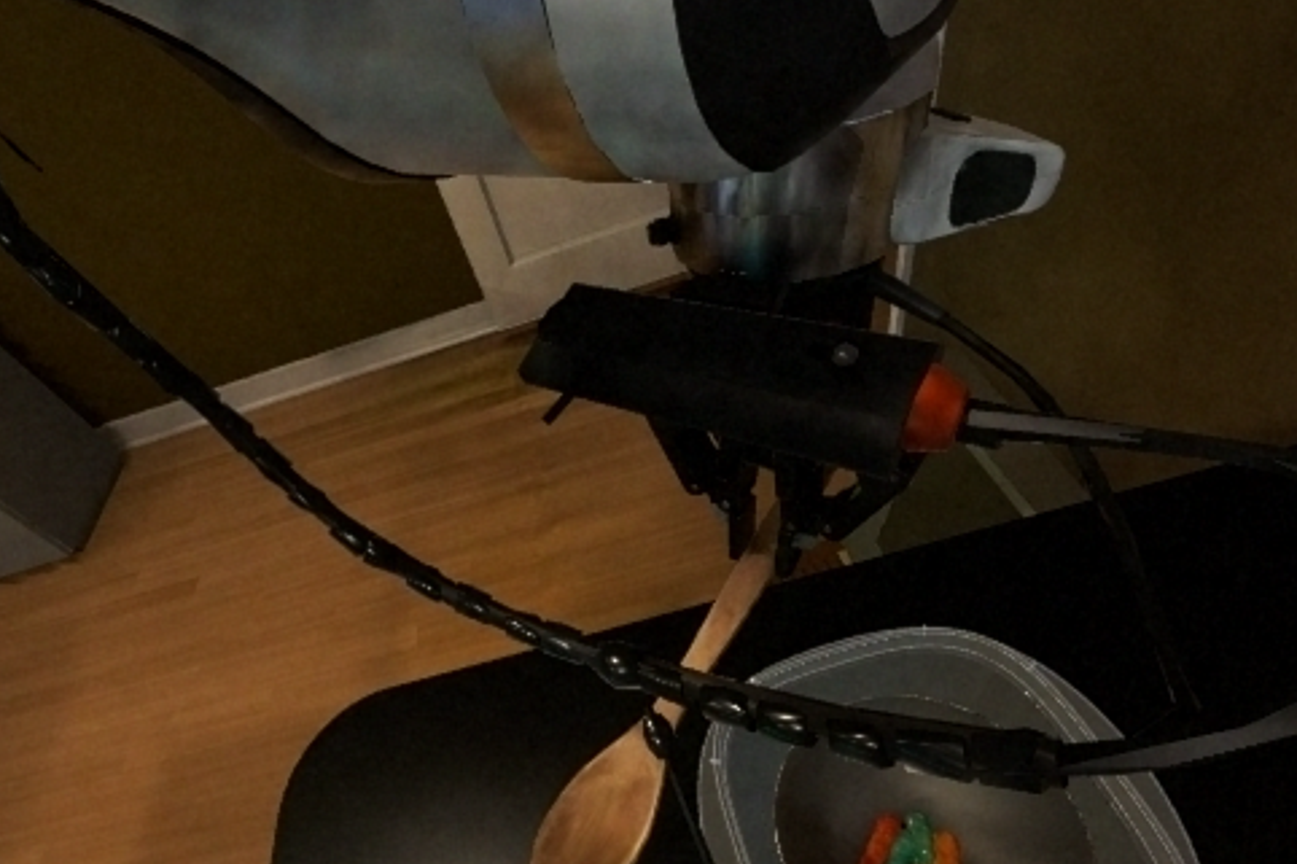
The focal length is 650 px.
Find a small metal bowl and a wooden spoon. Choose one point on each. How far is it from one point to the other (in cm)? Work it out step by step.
Small metal bowl: at (822, 822), depth ≈ 33.1 cm
Wooden spoon: at (606, 789), depth ≈ 31.7 cm
Offset across the image ≈ 11.3 cm
Depth offset = 33.1 − 31.7 = 1.4 cm
Distance = √(offset across the image² + depth offset²) = √(11.3² + 1.4²) = 11.4 cm
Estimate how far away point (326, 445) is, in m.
1.950
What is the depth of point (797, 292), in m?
0.237
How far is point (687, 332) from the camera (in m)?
0.208
